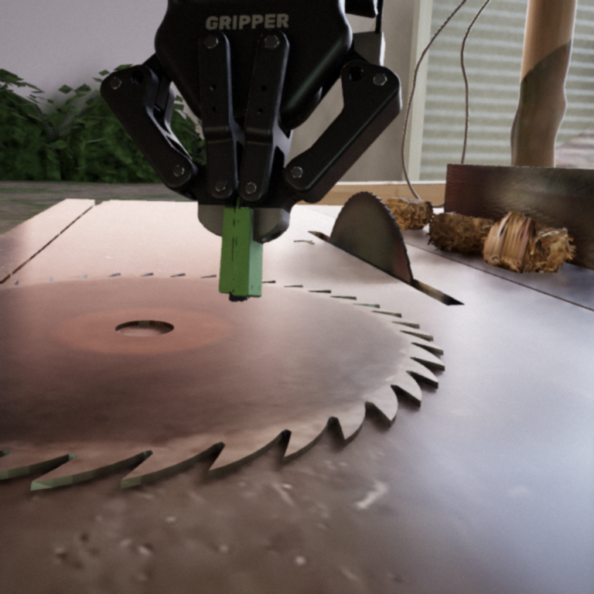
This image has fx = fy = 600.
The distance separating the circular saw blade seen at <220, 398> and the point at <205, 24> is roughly 15.3 cm.
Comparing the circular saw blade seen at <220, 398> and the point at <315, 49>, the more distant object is the point at <315, 49>.
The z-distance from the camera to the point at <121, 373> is 22.6 cm.
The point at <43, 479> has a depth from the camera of 15.1 cm.
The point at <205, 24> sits 24.7 cm from the camera.
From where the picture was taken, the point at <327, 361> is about 25.0 cm away.
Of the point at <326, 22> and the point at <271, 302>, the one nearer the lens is the point at <326, 22>.
